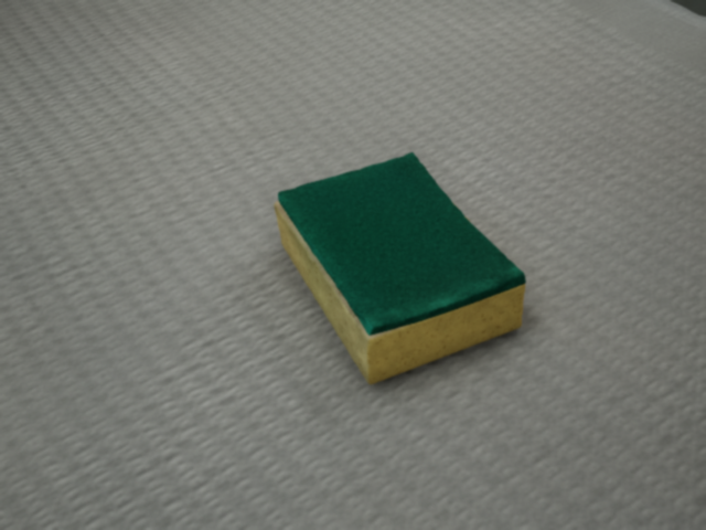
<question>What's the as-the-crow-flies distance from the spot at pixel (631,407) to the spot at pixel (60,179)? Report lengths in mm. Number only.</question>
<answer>285</answer>
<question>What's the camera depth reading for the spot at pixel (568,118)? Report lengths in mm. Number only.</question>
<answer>485</answer>
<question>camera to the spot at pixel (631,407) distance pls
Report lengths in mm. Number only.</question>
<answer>337</answer>
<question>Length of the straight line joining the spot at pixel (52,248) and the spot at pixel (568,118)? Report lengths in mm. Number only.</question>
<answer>264</answer>
